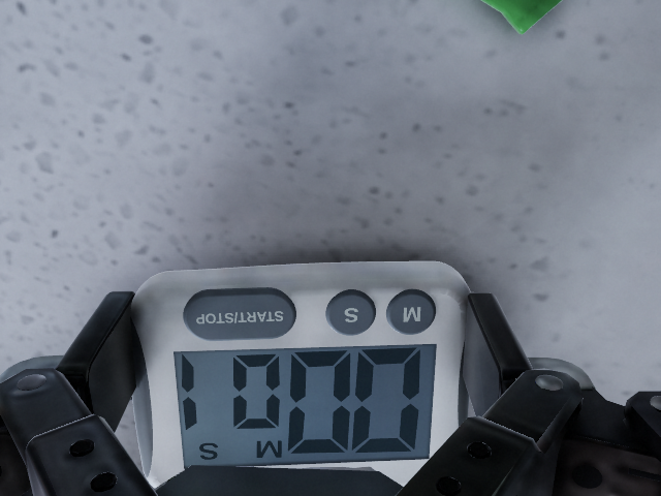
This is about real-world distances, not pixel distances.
How much is the distance from point (93, 379) to point (544, 494)? Tell me briefly.
Answer: approx 8.7 cm
How far does point (544, 494) lie from the point of view of this shot? Tell me briefly.
Answer: Around 11.2 cm.
How far back from the lens is point (225, 119)? Tell me briefly.
Answer: 16.7 cm, roughly.
What's the distance from my viewpoint to point (590, 364)? Tell me briefly.
Answer: Approximately 19.4 cm.
In terms of distance from the camera, by what margin does point (231, 91) exceed point (93, 379)? Tell me briefly.
Answer: The gap is 3.2 cm.
how far away is point (647, 37) from the camera in this shot
Tell me briefly.
Answer: Estimated at 16.1 cm.
How far does the camera sit from point (469, 39)? Tell me briefly.
Answer: Estimated at 16.1 cm.
